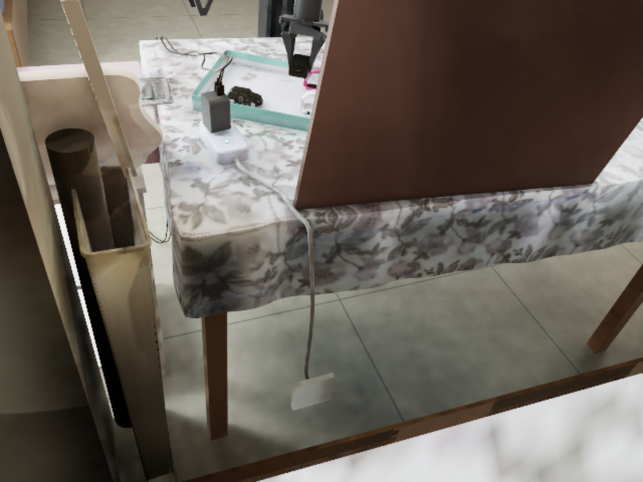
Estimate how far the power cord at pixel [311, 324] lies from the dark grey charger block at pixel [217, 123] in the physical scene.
0.415 meters.

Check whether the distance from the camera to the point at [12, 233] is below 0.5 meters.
No.

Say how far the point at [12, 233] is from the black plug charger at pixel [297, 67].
0.697 meters.

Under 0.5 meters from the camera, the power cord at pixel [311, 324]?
No.

